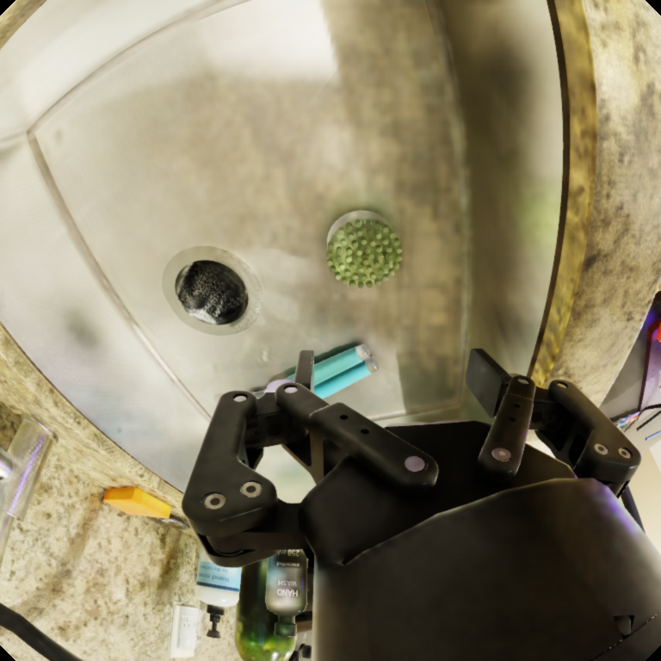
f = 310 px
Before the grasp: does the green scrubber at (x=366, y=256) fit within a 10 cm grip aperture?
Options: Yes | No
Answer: Yes
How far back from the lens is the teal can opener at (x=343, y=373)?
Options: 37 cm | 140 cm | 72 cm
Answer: 37 cm
